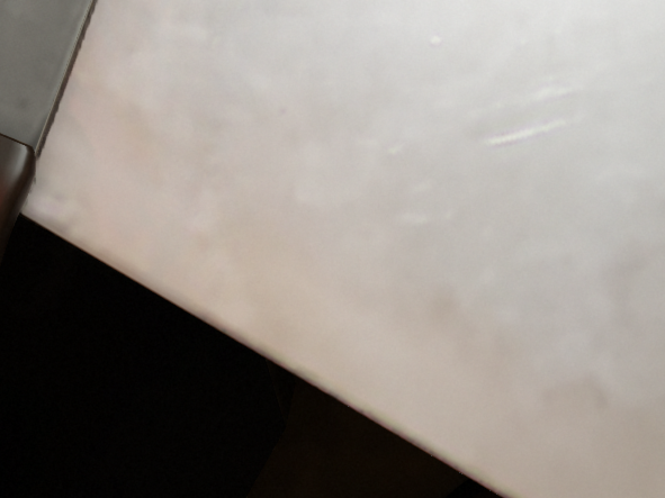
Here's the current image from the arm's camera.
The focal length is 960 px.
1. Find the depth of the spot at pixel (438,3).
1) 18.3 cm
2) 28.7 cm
2) 28.7 cm
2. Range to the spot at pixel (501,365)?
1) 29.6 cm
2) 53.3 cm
1) 29.6 cm
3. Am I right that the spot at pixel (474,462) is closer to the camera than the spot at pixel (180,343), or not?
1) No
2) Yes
2) Yes
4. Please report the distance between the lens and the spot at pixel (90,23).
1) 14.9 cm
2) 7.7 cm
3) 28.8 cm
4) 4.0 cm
3) 28.8 cm
